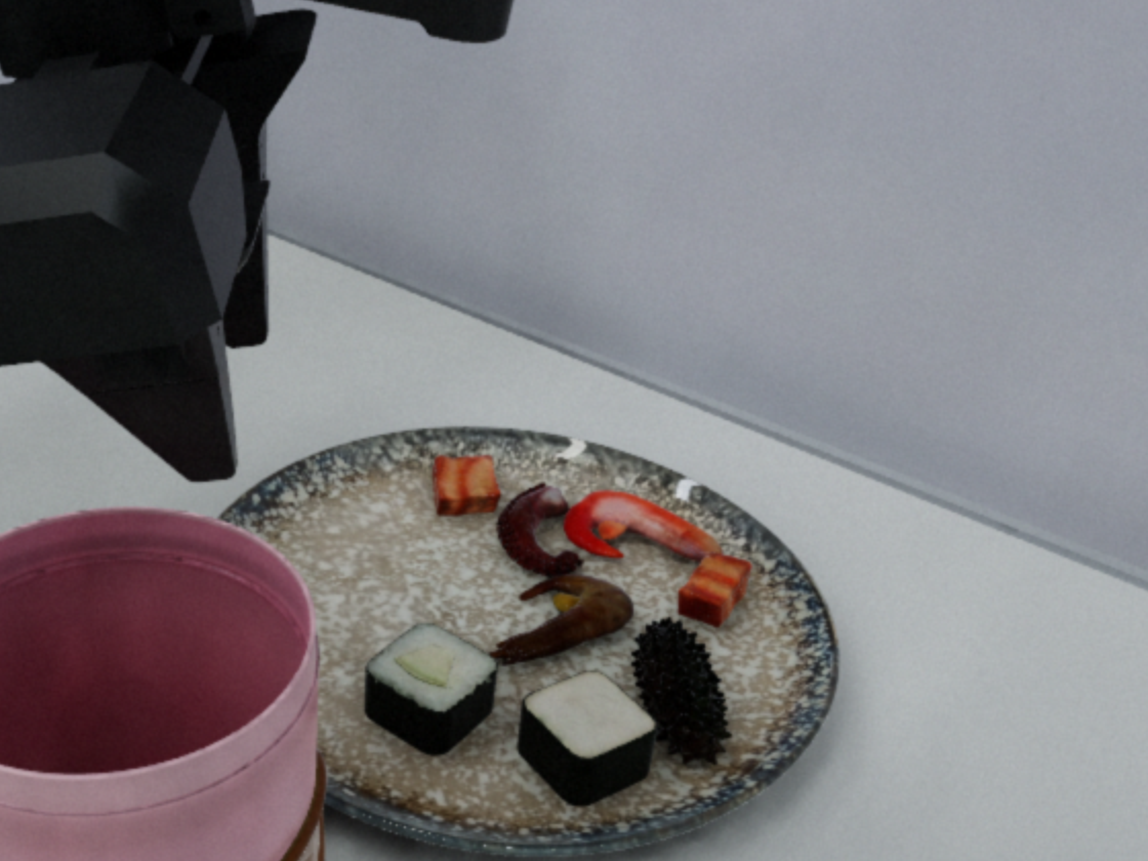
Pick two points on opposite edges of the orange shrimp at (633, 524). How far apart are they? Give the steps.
Actual size ≈ 6.2 cm
Edge pixels: (564, 521), (698, 527)
Size in the image = sqrt((698 - 564)^2 + (527 - 521)^2) = 134 px
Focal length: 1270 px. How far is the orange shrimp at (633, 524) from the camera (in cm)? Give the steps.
Depth = focal length * actual size / size in the image = 1270 * 6.2 / 134 = 58.8 cm
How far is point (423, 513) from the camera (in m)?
0.616
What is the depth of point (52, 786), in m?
0.278
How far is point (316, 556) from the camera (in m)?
0.583
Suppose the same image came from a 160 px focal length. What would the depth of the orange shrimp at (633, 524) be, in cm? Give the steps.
Depth = focal length * actual size / size in the image = 160 * 6.2 / 134 = 7.4 cm
